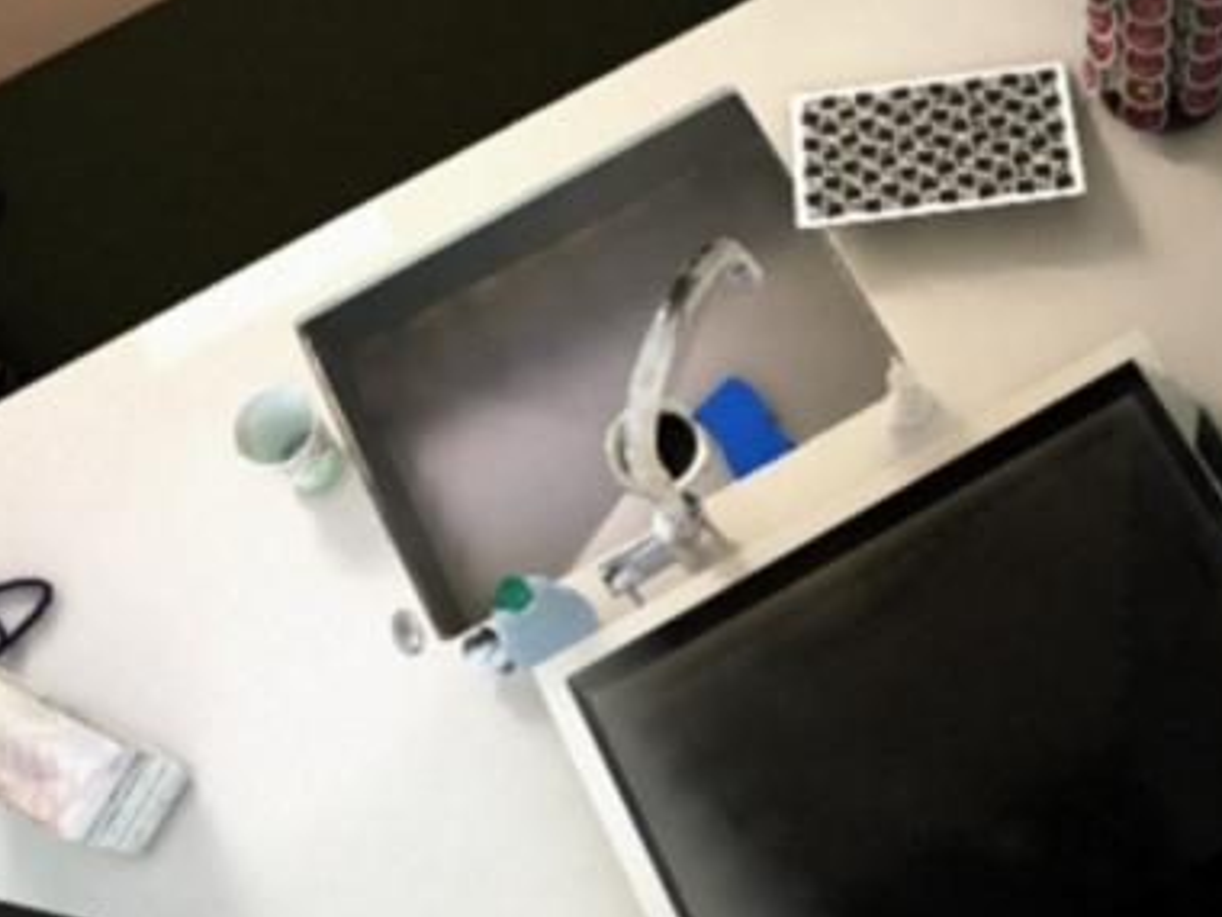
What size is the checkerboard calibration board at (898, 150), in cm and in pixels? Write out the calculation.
True size: about 29.7 cm
Edges: (794, 163), (1073, 129)
Apparent size = sqrt((1073 - 794)^2 + (163 - 129)^2) = 281 px
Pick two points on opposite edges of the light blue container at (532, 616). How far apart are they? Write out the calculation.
True size: about 8.1 cm
Edges: (498, 637), (575, 591)
Apparent size = sqrt((575 - 498)^2 + (637 - 591)^2) = 90 px
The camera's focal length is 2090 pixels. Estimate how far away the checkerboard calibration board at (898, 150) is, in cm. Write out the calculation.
Distance from the camera = focal length * true size / apparent size = 2090 * 29.7 / 281 = 220.9 cm
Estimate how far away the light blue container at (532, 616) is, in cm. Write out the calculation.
Distance from the camera = focal length * true size / apparent size = 2090 * 8.1 / 90 = 188.1 cm
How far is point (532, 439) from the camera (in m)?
2.349
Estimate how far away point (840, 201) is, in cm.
217.5
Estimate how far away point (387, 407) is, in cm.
237.9
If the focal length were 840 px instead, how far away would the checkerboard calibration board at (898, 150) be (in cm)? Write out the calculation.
Distance from the camera = focal length * true size / apparent size = 840 * 29.7 / 281 = 88.8 cm
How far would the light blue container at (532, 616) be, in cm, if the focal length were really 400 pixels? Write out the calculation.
Distance from the camera = focal length * true size / apparent size = 400 * 8.1 / 90 = 36.0 cm
